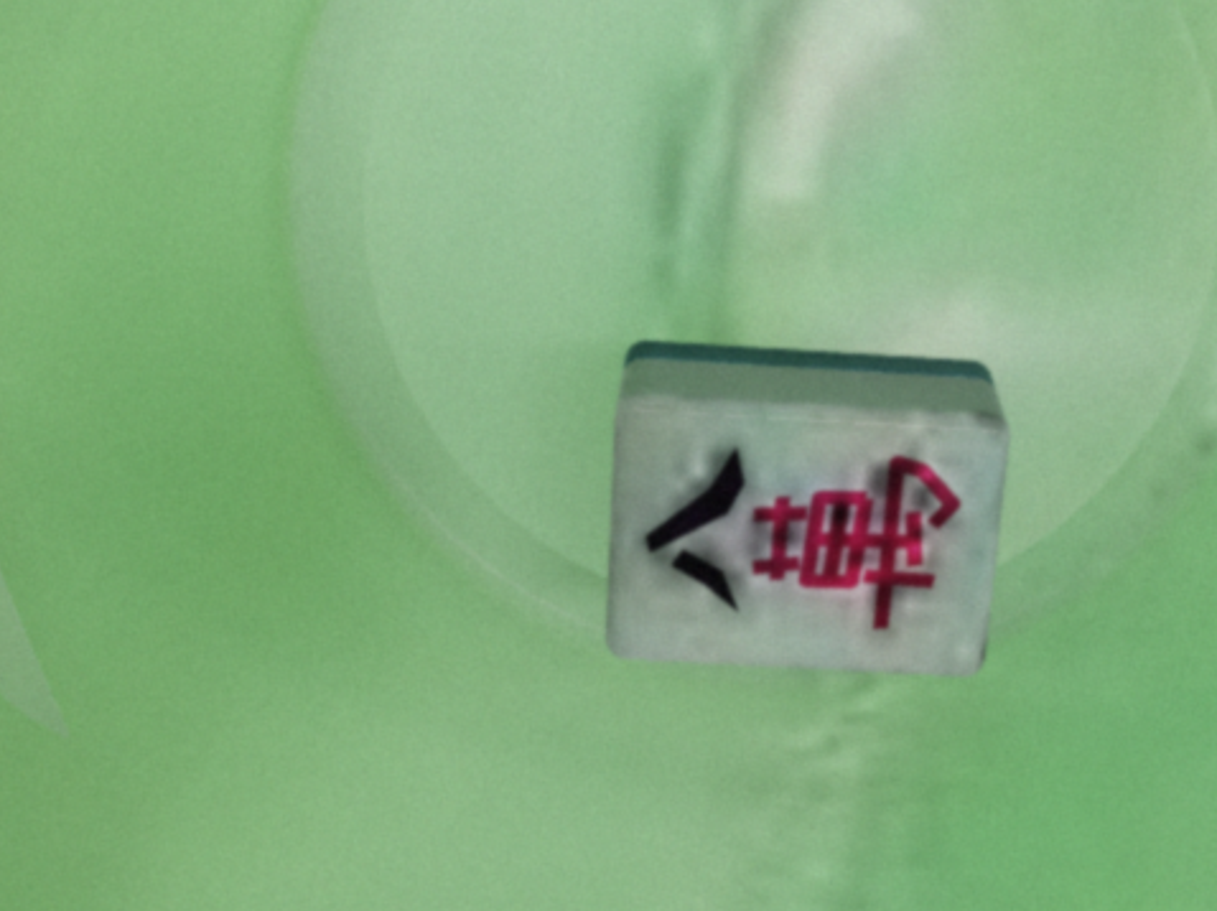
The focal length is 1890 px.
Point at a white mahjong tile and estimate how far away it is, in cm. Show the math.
Position in the image: (785, 474)
Endpoints: (611, 498), (1000, 519)
Apparent span = sqrt((1000 - 611)^2 + (519 - 498)^2) = 390 px
Actual span: about 4.4 cm
Depth = focal length * actual span / apparent span = 1890 * 4.4 / 390 = 21.3 cm
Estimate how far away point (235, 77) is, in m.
0.191
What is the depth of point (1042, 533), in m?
0.238
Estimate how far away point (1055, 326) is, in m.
0.225
